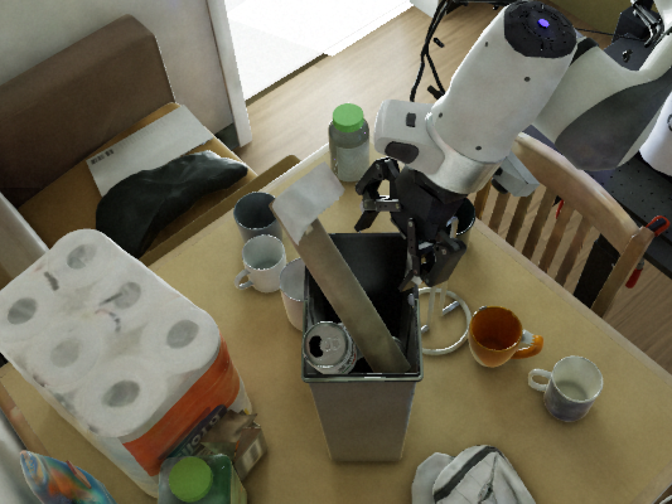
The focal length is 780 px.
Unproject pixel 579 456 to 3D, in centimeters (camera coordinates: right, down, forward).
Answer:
(38.6, 32.5, 123.4)

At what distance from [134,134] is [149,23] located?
30.5cm

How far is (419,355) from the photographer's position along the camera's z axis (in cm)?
95.7

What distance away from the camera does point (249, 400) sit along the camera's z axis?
1.288m

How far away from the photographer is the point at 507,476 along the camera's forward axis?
46.81 inches

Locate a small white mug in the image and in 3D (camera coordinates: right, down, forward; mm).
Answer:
[259,250], at (-142, -3, 1430)

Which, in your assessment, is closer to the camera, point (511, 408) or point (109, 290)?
point (109, 290)

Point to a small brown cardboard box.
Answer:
[231,439]

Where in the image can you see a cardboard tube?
(298, 228)

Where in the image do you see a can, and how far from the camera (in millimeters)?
[324,345], 895 millimeters

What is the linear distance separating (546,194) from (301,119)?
1382mm

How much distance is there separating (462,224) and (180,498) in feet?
2.394

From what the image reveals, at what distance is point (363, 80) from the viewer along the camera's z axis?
2.814 meters

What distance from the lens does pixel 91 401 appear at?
1008 millimetres

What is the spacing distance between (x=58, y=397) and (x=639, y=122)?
2.538ft

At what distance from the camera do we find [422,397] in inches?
51.26

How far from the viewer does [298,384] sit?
132.5 centimetres

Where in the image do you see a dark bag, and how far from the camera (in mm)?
[129,218], 1839 mm

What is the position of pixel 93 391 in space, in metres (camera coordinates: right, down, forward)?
(-0.318, 0.183, 1.016)

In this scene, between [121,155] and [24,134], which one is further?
[121,155]

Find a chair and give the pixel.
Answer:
(603, 217)

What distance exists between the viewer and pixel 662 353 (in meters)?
2.165

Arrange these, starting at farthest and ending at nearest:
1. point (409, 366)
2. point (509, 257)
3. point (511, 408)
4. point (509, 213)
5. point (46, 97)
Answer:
point (509, 213) → point (46, 97) → point (509, 257) → point (511, 408) → point (409, 366)
